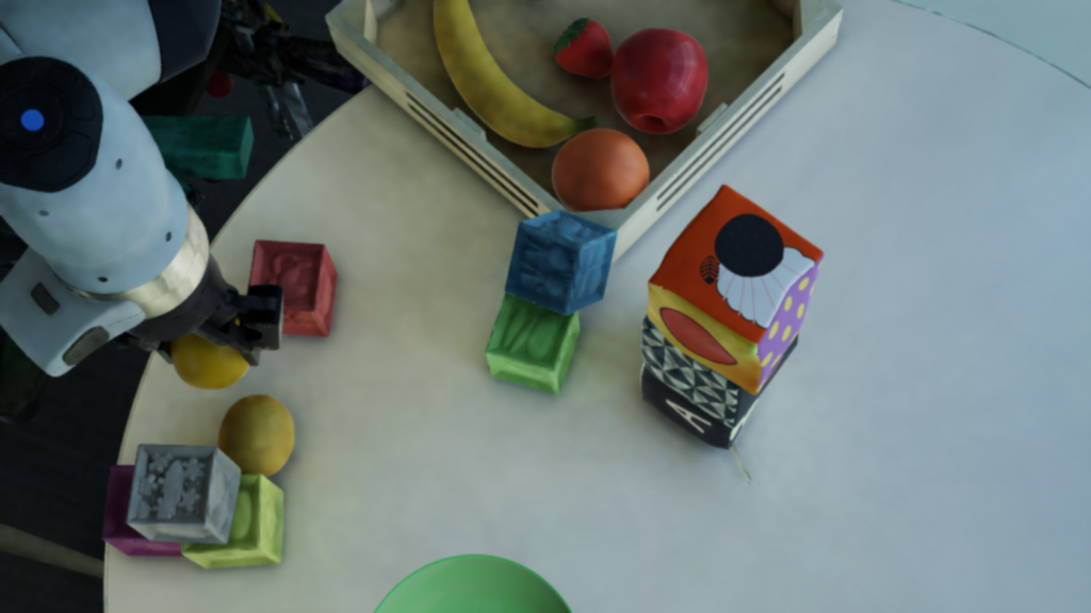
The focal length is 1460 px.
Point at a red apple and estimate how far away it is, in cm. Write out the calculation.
Pixel: (641, 85)
Endpoints: (658, 27), (658, 133)
Size in the image = 133 - 27 = 106 px
Real size ≈ 8.2 cm
Distance = focal length · real size / size in the image = 1460 · 8.2 / 106 = 112.9 cm
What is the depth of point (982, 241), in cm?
111.8
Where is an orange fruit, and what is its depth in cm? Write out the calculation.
Pixel: (595, 162)
Endpoints: (552, 173), (647, 165)
Size in the image = √((647 - 552)² + (173 - 165)²) = 95 px
Real size ≈ 7.2 cm
Distance = focal length · real size / size in the image = 1460 · 7.2 / 95 = 110.7 cm
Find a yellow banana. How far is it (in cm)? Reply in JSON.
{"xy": [535, 130], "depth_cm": 113.2}
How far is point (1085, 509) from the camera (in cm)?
103.9
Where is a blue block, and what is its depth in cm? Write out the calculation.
Pixel: (548, 269)
Endpoints: (512, 251), (608, 272)
Size in the image = √((608 - 512)² + (272 - 251)²) = 98 px
Real size ≈ 7.5 cm
Distance = focal length · real size / size in the image = 1460 · 7.5 / 98 = 111.7 cm
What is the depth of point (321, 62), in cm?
131.7
